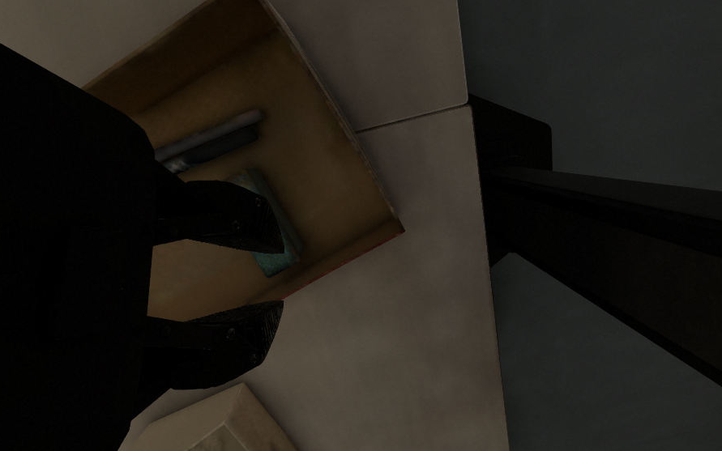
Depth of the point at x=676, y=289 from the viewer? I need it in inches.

9.5 in

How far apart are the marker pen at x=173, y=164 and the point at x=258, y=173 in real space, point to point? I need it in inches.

3.1 in

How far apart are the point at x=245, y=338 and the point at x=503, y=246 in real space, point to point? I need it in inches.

32.0 in

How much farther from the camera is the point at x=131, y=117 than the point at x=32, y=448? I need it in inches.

8.9 in

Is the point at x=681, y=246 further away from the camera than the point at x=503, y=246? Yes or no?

No

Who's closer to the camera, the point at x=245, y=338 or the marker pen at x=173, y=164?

The point at x=245, y=338

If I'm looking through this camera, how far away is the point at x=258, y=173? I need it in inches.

11.3 in

